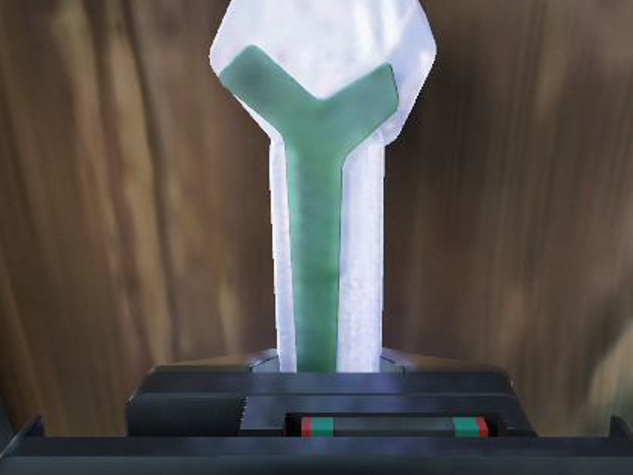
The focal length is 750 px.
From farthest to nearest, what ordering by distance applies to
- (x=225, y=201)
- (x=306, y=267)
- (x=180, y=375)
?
(x=225, y=201) → (x=306, y=267) → (x=180, y=375)

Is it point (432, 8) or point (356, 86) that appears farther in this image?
point (432, 8)

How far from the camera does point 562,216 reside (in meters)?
0.22

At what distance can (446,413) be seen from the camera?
12.0cm

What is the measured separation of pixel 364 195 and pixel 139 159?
7.4 centimetres

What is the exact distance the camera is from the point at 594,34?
0.19 metres

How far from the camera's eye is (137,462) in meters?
0.11

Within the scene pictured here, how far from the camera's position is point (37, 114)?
20.0 centimetres

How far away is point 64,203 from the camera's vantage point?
8.34 inches

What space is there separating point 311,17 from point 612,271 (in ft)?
0.44

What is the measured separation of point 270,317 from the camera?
23.2 cm

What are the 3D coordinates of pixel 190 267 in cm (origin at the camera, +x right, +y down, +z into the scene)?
(-3.7, 0.9, 22.3)

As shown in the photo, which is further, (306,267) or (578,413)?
(578,413)

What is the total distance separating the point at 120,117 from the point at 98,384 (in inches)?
3.58

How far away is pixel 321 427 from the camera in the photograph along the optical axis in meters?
0.12

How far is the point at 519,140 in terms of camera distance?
0.676ft

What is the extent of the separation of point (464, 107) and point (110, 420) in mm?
152

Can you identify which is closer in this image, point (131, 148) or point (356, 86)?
point (356, 86)

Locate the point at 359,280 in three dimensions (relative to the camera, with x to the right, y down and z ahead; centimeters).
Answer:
(1.0, 1.0, 17.4)

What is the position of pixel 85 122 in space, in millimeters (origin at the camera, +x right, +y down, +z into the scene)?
(-61, -31, 201)

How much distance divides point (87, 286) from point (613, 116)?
0.16 metres

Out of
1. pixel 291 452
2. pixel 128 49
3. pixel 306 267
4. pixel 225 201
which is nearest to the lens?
pixel 291 452
